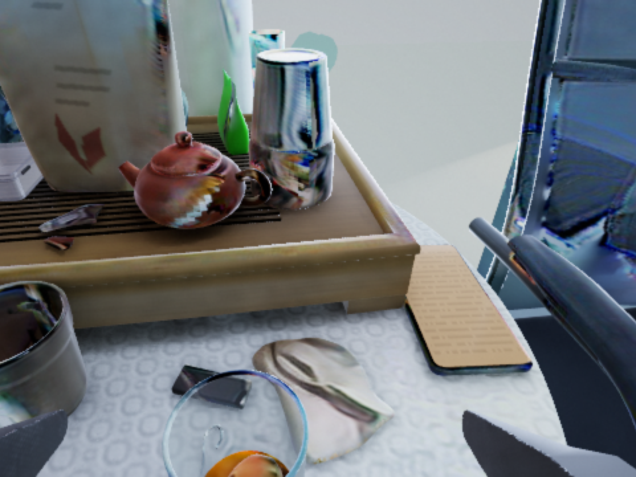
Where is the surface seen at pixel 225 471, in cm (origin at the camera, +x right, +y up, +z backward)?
(-4.8, -12.0, -20.9)

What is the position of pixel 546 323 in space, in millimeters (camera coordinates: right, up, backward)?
(358, -135, -677)

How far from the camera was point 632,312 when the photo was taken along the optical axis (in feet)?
2.338

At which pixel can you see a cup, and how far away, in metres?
(32, 321), 0.262 metres

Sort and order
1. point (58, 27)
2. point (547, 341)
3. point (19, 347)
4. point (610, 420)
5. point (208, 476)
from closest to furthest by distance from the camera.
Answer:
point (208, 476), point (19, 347), point (58, 27), point (610, 420), point (547, 341)

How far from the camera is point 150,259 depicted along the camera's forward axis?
0.915ft

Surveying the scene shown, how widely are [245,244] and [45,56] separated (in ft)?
0.709

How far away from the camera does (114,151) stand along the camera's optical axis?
1.127 feet

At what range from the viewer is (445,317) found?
0.334 meters

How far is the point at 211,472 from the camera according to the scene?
20.8cm

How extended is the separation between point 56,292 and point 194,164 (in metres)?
0.125

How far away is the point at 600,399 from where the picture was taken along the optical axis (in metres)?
0.565

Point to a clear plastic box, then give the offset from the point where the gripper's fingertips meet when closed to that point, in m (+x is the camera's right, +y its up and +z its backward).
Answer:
[11,164], offset (-0.262, 0.113, -0.236)

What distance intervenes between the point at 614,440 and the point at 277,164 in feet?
1.709

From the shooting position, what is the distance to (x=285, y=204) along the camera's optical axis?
350 millimetres

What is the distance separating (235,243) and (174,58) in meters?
0.168

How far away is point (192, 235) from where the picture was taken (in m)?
0.318

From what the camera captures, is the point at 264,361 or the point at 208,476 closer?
the point at 208,476

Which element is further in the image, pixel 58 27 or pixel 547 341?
pixel 547 341
